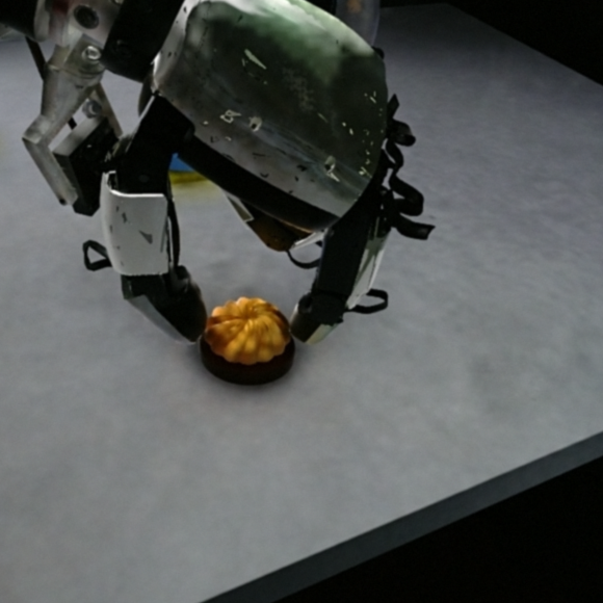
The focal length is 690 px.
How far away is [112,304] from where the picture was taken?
38.0 cm

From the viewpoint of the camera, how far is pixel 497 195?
19.71 inches

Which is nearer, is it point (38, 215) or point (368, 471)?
point (368, 471)

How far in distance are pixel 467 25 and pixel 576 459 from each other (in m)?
0.609

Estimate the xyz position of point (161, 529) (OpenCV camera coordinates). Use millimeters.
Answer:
(-56, 91, 276)

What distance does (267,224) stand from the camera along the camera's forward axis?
31.3 cm

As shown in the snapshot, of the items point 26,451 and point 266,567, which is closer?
point 266,567

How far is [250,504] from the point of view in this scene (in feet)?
0.944

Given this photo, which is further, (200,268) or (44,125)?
(200,268)

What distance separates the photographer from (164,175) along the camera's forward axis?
0.859 ft

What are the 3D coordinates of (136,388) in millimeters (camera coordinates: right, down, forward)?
(-79, 42, 334)

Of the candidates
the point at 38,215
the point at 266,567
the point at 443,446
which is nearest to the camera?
the point at 266,567

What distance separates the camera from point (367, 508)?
290mm

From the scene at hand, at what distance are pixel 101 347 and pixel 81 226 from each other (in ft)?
0.374

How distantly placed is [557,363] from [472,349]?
0.045 m

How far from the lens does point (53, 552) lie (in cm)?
26.6

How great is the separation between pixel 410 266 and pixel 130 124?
0.263 meters

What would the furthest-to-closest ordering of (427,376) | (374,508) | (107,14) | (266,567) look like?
(427,376)
(374,508)
(266,567)
(107,14)

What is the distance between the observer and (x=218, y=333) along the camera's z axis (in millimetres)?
335

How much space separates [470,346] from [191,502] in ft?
0.565

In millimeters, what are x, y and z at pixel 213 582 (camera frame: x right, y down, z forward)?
(-33, 106, 260)

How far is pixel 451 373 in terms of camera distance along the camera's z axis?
356mm

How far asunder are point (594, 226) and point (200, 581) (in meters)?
0.361
